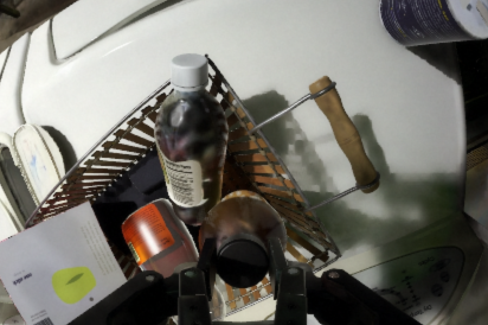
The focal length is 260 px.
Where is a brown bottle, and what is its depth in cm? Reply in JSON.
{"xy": [190, 146], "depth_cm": 20.9}
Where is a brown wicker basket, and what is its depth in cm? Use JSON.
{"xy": [341, 132], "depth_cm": 19.4}
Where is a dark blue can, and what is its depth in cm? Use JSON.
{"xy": [427, 14], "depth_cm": 18.9}
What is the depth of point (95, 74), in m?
0.30
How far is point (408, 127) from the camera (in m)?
0.32
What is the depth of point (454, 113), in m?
0.31
